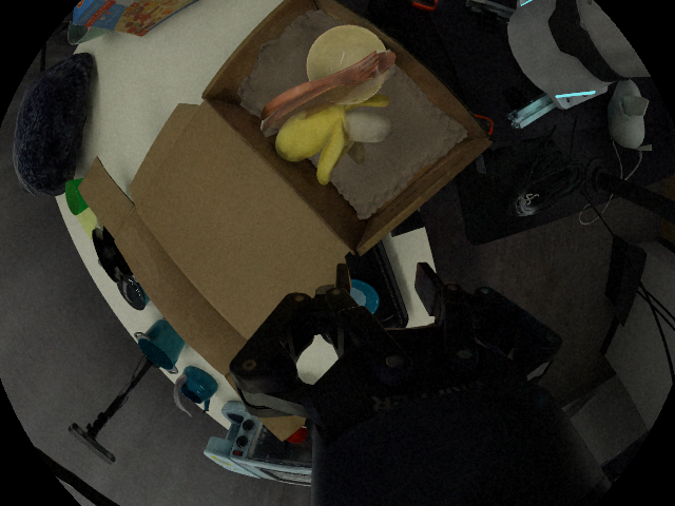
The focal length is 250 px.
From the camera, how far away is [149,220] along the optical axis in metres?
0.236

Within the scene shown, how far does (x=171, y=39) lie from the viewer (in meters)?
0.235

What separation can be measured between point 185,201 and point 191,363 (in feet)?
1.908

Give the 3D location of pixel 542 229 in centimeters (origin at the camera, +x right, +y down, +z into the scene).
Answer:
(113.4, -13.1, 103.9)

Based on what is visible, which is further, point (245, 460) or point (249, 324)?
point (245, 460)

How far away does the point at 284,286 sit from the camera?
23.7cm

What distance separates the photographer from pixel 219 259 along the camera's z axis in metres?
0.239

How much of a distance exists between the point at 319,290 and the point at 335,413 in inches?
3.16

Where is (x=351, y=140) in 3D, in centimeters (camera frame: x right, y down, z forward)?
(1.5, -11.5, 23.6)

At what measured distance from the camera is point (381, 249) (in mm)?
333

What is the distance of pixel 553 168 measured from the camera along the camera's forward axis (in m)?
0.308

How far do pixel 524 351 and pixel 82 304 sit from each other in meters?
1.193

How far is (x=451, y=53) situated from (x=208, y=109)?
336 millimetres

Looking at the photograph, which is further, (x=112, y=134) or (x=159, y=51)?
(x=112, y=134)

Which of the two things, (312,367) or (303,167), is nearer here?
(303,167)

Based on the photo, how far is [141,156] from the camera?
1.091 feet

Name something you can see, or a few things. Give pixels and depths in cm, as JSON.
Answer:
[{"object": "reddish-brown utensils", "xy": [303, 96], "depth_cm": 20.4}, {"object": "teal pot", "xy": [162, 341], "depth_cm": 45.8}, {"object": "dark blue mottled mound", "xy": [70, 166], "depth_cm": 28.7}, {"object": "plush banana", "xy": [315, 131], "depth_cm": 21.2}]

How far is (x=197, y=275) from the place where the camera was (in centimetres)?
24.6
